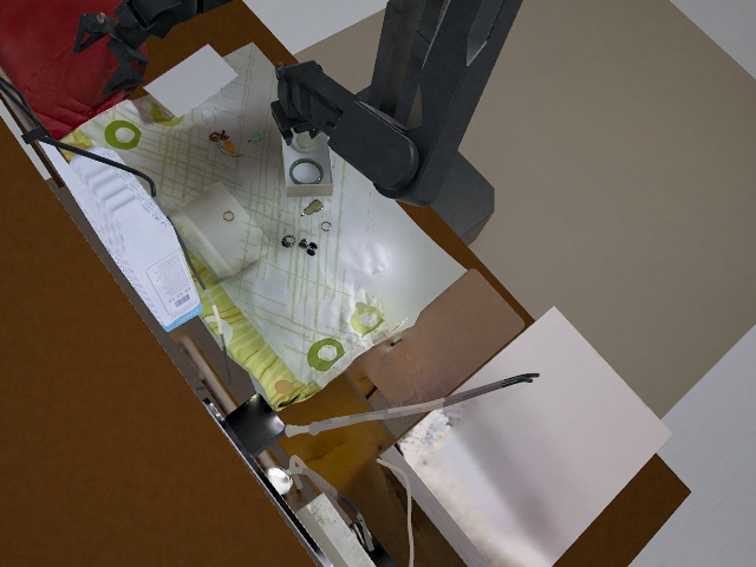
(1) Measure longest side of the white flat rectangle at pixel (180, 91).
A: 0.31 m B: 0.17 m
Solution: B: 0.17 m
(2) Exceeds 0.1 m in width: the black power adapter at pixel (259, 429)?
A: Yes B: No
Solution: B: No
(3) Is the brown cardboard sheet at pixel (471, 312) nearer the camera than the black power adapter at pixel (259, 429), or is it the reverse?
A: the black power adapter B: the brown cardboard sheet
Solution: A: the black power adapter
